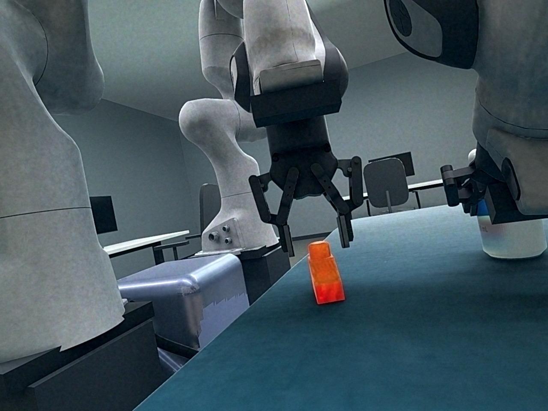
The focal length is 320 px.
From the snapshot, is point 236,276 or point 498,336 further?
point 236,276

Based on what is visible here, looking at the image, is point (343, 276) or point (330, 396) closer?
point (330, 396)

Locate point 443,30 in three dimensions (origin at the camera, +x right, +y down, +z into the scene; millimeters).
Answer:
(111, -114, 206)

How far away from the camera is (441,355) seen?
0.673ft

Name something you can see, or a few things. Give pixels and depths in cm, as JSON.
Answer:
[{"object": "orange block", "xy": [319, 265], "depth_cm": 36.5}]

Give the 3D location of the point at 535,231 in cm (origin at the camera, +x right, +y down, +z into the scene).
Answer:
(29.4, 2.9, 35.4)

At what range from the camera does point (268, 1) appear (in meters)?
0.37

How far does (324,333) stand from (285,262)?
22.38 inches

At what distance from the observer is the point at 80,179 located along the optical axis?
0.37m

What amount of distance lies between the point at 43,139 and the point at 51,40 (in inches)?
4.87

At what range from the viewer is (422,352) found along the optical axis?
0.21 m

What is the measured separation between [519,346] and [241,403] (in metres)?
0.18

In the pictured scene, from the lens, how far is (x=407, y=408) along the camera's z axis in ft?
0.54

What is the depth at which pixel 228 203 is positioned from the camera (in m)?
0.78

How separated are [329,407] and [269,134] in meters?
0.28

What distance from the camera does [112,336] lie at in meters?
0.36

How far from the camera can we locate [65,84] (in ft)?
1.28

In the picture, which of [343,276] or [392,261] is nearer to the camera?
[343,276]
